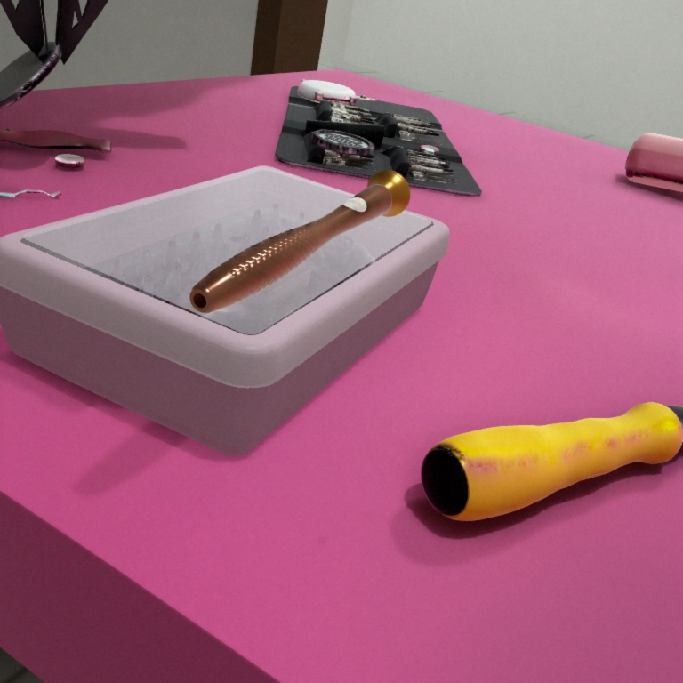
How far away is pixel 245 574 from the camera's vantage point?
0.125 m

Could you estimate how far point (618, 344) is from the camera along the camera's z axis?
0.237 meters

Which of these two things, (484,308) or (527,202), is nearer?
(484,308)

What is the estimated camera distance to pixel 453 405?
0.610 feet

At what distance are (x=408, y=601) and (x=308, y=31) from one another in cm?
98.2

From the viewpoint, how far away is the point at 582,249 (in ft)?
1.050

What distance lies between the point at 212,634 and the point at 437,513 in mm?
55

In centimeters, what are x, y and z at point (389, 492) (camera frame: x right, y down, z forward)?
(1.0, 3.2, 15.1)

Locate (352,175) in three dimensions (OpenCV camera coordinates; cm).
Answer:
(0.6, -8.3, 35.4)

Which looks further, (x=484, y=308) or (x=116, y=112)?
(x=116, y=112)

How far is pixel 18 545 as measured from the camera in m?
0.136

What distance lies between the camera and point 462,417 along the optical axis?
182 mm

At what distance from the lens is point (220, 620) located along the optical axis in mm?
116

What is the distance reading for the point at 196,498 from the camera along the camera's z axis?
0.139 meters

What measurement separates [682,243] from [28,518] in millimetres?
334

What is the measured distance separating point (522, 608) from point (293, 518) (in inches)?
1.82
